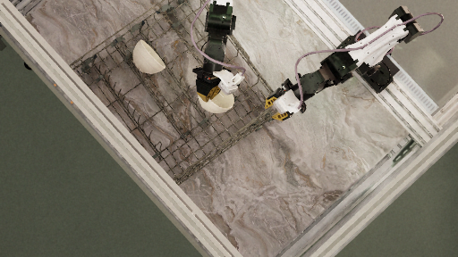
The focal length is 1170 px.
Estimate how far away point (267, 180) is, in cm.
367.3
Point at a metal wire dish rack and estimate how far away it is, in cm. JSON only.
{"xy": [173, 10], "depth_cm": 370.0}
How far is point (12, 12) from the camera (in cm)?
274.2
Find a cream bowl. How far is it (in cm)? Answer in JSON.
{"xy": [142, 49], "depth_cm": 357.0}
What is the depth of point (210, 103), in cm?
339.7
